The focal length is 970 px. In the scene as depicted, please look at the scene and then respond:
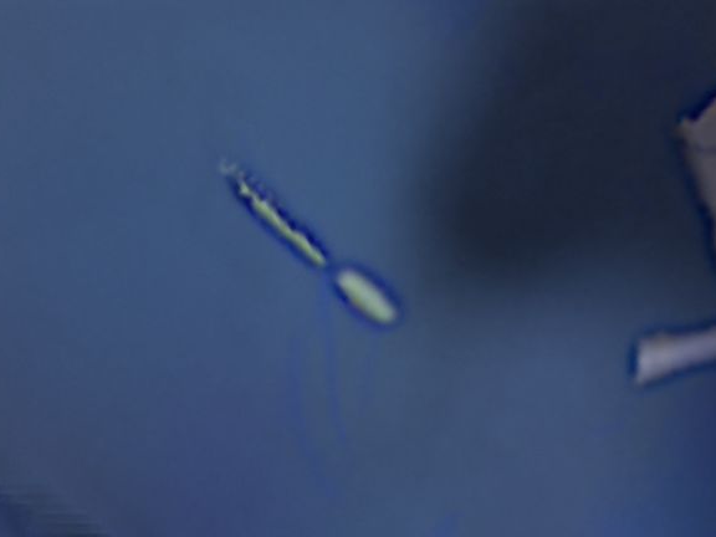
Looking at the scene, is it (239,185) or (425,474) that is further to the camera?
(425,474)

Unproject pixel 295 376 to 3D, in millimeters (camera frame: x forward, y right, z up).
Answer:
(204, -13, -23)

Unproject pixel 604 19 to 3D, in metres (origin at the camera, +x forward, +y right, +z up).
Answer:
(0.194, 0.049, 0.050)

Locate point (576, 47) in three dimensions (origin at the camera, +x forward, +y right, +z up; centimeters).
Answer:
(19.4, 4.3, 4.4)

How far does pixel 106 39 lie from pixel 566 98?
0.305 ft

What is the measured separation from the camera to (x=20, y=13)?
189 millimetres

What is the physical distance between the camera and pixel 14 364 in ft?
0.67

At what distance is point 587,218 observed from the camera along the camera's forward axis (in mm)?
208

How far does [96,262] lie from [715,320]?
0.440 ft

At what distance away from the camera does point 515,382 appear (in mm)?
214

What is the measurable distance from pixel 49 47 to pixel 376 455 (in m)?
0.11

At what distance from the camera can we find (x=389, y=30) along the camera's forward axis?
7.52 inches

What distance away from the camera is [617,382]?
0.699ft

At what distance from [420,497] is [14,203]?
110 mm

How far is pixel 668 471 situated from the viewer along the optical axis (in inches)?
8.47

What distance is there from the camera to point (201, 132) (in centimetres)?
19.8

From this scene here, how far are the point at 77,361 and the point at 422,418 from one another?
75 mm

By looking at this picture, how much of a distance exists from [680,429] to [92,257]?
0.13 metres

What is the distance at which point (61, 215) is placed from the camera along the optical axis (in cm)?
20.0
